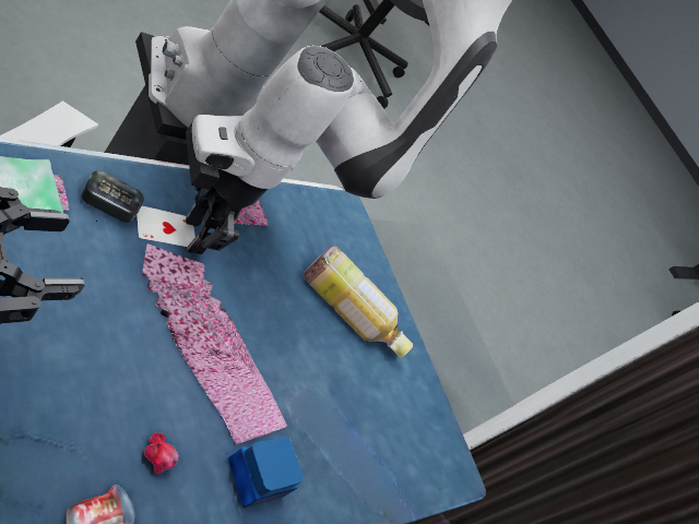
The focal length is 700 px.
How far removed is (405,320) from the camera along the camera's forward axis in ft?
3.962

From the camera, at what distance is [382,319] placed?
42.38 inches

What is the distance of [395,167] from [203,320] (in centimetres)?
32.8

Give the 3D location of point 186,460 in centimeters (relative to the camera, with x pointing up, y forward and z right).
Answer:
(-23.0, 81.2, -19.0)

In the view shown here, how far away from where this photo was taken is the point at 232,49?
102.0 centimetres

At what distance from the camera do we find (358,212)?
51.15 inches

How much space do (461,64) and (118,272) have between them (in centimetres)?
49.7

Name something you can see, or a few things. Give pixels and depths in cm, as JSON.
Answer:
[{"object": "yellow tea bottle", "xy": [374, 328], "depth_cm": 108.2}, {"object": "playing card", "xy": [153, 227], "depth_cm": 97.2}, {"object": "blue block", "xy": [279, 473], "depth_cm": 81.5}]

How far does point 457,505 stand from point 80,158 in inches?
29.01

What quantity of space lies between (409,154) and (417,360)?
1.419 feet

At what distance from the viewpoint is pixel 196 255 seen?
99.4cm

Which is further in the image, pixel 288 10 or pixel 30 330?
pixel 288 10

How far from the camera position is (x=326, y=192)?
1270 millimetres

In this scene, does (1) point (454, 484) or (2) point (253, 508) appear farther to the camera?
(1) point (454, 484)

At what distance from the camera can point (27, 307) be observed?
60.9cm

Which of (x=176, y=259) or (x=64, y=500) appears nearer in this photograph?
(x=64, y=500)

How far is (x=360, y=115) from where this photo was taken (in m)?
0.859

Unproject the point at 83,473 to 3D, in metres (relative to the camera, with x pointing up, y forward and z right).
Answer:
(-0.222, 0.732, -0.279)
